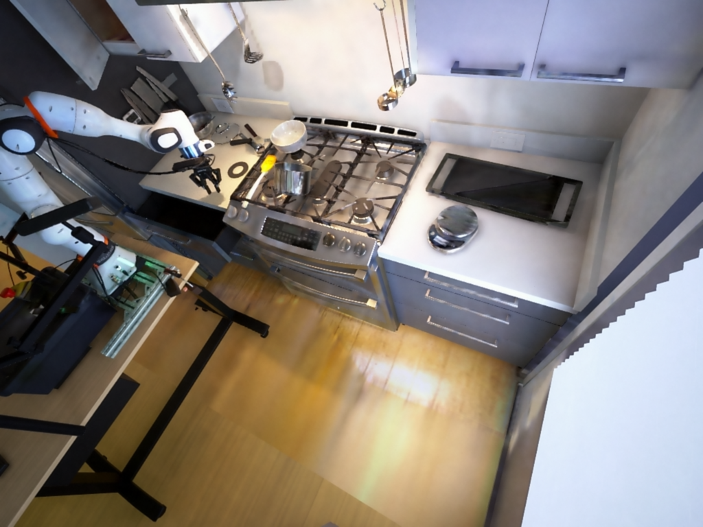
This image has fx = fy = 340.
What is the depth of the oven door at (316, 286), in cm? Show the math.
Physical span ≈ 73.7 cm
Endpoints: (269, 269), (392, 315)
Apparent span = sqrt((392 - 269)^2 + (315 - 269)^2) = 131 px
Distance = focal length * physical span / apparent span = 340 * 73.7 / 131 = 191.3 cm
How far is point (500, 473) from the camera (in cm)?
155.6
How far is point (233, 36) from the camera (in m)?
1.552
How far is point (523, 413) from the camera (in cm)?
150.2
